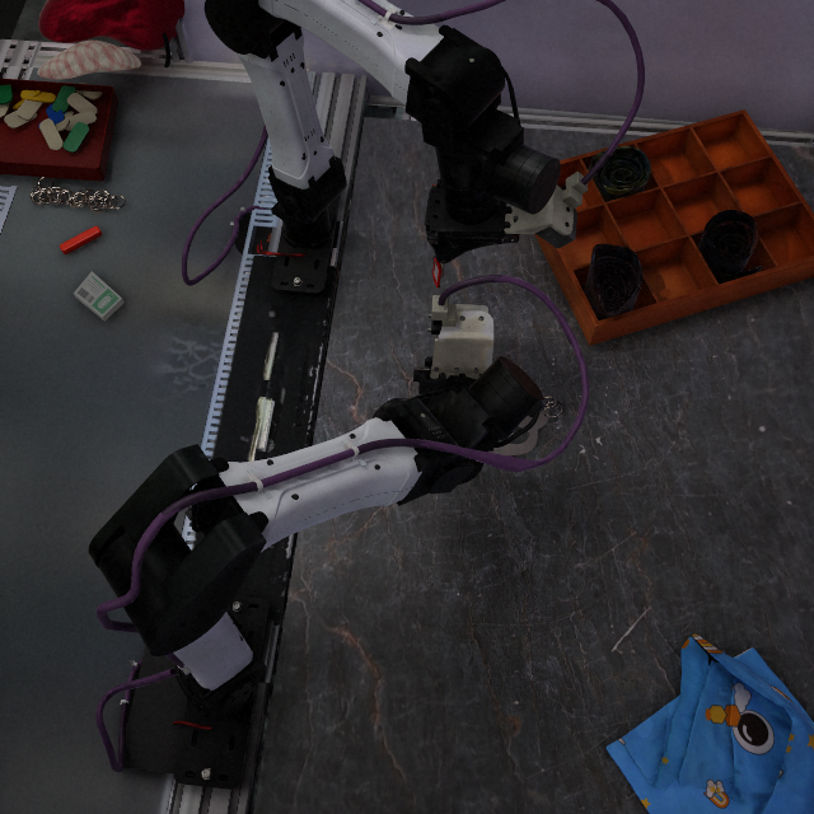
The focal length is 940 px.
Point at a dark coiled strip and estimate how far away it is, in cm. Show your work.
Location: (618, 294)
Edges: (606, 318), (621, 246)
Span in pixels = √((621 - 606)² + (318 - 246)²) = 74 px
Actual span ≈ 9.6 cm
Depth = focal length · actual span / span in pixels = 940 · 9.6 / 74 = 121.9 cm
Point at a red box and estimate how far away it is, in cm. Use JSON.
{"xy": [88, 154], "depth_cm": 135.0}
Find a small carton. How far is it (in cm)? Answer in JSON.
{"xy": [96, 293], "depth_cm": 124.2}
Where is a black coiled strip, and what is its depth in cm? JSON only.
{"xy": [720, 234], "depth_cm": 123.2}
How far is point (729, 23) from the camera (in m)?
1.275
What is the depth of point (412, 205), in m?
1.320
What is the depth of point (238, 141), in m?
1.371
